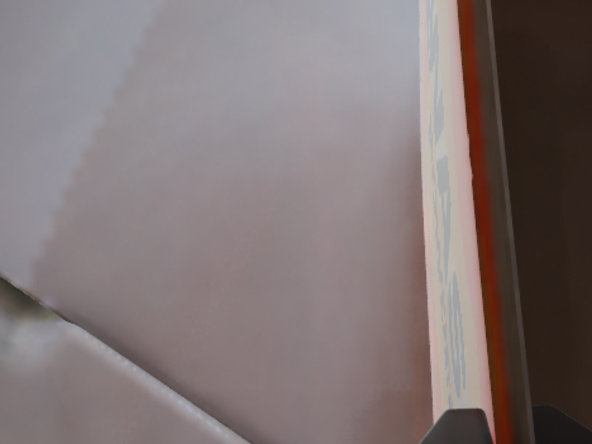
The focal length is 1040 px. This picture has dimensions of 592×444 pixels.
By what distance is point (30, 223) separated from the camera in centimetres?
35.0

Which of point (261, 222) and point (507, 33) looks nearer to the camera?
point (507, 33)

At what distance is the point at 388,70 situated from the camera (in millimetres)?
348

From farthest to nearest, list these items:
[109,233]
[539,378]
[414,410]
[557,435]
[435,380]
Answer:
[109,233] → [414,410] → [539,378] → [435,380] → [557,435]

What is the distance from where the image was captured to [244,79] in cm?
35.2

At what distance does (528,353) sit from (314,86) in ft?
0.394

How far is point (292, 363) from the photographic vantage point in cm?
33.1

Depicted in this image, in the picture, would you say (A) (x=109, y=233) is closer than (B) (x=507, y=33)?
No

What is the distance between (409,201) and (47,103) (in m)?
0.127

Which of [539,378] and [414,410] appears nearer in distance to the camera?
[539,378]

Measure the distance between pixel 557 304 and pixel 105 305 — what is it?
145mm

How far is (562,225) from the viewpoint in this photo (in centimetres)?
28.8

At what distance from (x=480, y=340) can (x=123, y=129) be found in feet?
0.820

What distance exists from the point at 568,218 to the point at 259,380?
0.361ft

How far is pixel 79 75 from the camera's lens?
359 millimetres

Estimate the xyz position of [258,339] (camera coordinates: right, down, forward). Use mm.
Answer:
(-12, 37, 334)

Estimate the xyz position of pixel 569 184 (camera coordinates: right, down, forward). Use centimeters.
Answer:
(7.8, -1.1, 29.1)

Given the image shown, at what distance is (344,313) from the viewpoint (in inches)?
13.10

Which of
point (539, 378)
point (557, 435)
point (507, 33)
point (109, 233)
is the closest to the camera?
point (557, 435)

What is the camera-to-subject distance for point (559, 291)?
0.934ft

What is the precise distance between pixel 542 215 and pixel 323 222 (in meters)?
0.078

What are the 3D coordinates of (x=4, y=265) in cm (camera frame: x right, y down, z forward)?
(-9.5, 1.4, 34.8)

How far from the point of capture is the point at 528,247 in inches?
11.35
